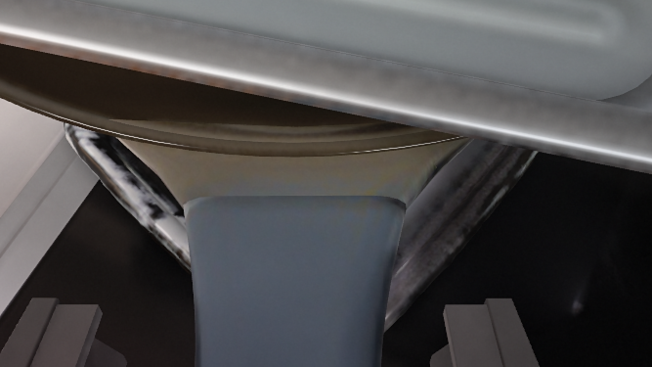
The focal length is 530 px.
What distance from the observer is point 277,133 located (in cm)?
13.2

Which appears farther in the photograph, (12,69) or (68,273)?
(68,273)

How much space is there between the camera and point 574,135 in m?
0.093

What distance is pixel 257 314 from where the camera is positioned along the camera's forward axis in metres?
0.110

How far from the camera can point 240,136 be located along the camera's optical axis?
5.13 inches

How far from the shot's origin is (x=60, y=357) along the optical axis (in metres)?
0.089

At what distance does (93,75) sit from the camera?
0.193m

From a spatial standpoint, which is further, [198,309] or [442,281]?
[442,281]

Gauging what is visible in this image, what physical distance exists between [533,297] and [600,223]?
59mm

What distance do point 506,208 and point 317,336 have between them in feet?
0.708

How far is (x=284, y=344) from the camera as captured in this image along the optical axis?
10.7 centimetres

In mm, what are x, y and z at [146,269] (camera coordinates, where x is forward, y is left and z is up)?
(282, 96, -46)

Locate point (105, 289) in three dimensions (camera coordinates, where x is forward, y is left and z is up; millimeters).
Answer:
(278, 116, -56)

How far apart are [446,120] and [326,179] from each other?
3.8 cm

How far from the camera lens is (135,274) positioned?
0.281 metres

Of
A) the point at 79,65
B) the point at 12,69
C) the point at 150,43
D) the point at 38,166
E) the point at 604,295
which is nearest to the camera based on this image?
the point at 150,43

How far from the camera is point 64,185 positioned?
11.83 inches

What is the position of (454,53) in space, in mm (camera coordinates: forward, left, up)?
(134, -33, 33)

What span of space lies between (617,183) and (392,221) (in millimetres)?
237

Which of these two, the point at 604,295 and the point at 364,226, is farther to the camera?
the point at 604,295

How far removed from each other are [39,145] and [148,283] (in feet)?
0.380

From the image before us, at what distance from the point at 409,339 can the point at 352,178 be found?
0.558 feet

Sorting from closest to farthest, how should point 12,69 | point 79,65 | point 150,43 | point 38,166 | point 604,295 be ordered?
point 150,43 → point 12,69 → point 79,65 → point 604,295 → point 38,166
